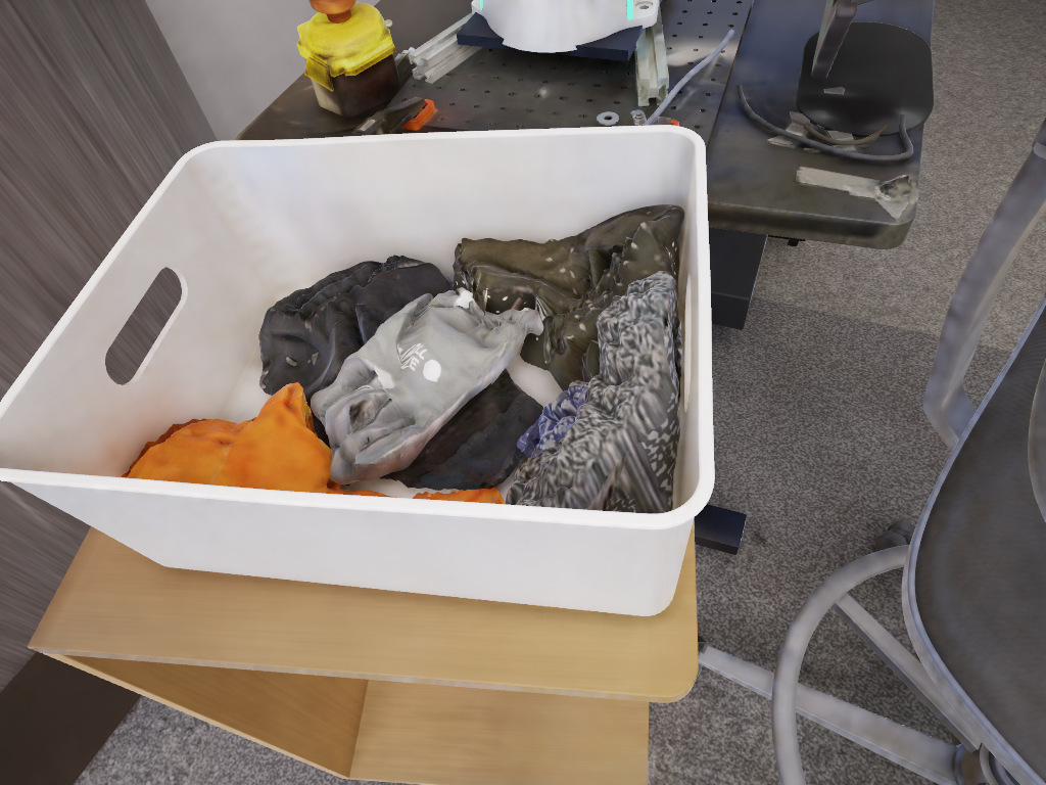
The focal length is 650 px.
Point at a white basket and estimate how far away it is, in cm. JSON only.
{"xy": [230, 199], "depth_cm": 52.9}
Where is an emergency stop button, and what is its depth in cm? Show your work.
Pixel: (351, 77)
Edge pixels: (327, 109), (372, 6)
Size in pixels = sqrt((372 - 327)**2 + (109 - 6)**2) = 112 px
Physical size ~ 10.3 cm
Depth = focal length * physical size / size in pixels = 650 * 10.3 / 112 = 59.8 cm
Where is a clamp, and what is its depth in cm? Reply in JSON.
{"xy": [400, 112], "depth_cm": 57.4}
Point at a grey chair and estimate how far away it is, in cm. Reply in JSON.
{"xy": [957, 589], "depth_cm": 34.5}
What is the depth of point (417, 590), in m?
0.413
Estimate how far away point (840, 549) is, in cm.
111.4
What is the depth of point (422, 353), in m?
0.467
